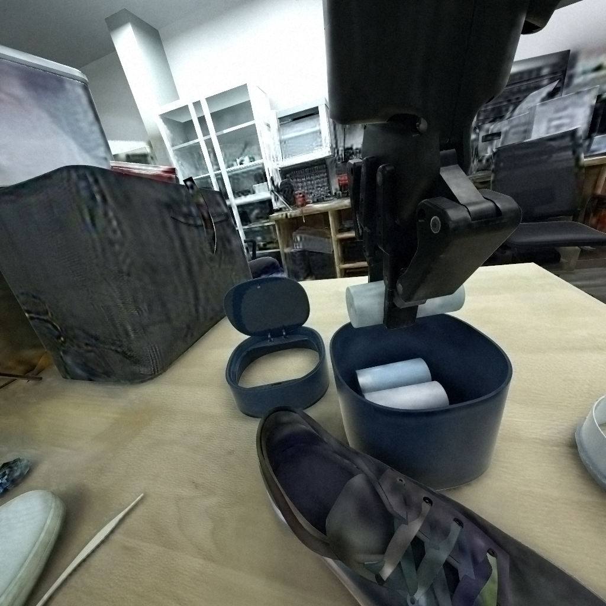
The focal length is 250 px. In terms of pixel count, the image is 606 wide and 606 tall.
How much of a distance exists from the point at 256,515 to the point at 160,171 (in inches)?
22.12

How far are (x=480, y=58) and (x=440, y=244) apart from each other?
61 mm

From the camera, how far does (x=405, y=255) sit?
0.462ft

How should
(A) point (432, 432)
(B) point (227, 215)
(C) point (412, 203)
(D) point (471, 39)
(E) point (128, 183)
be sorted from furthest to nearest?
(B) point (227, 215) > (E) point (128, 183) > (A) point (432, 432) > (C) point (412, 203) > (D) point (471, 39)

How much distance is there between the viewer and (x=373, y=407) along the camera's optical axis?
0.565 ft

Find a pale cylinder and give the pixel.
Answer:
(371, 300)

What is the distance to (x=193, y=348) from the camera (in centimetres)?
47.7

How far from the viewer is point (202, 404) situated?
0.338 m

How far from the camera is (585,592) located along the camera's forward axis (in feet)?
0.399

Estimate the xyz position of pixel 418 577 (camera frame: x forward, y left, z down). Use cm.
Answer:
(12.0, -5.5, 13.2)

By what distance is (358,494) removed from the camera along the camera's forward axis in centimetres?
14.7

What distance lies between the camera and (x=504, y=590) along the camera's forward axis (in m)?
0.120

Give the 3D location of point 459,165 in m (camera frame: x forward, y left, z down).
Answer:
(0.101, -0.063, -0.055)

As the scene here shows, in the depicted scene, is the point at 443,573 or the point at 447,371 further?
the point at 447,371

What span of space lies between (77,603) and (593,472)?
1.278 feet

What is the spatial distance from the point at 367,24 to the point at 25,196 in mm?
467

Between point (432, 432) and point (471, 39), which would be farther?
point (432, 432)

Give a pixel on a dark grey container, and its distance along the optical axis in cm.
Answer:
(118,277), 33.8 cm

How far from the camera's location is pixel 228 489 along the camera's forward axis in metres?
0.231
